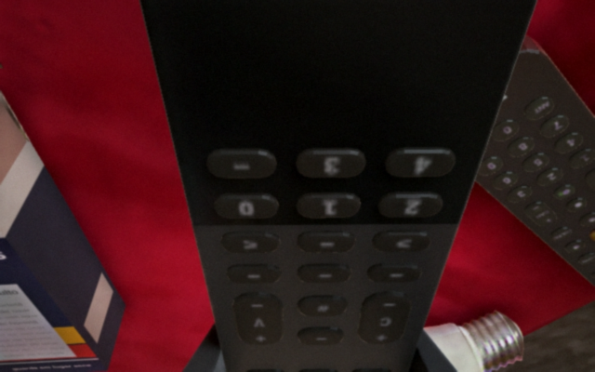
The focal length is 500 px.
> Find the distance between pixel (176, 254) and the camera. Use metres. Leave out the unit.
0.224
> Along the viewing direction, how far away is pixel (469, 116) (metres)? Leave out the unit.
0.063
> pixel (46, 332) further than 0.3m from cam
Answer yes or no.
No
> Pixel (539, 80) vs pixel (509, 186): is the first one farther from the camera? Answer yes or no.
No
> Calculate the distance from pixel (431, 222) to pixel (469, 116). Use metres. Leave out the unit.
0.020
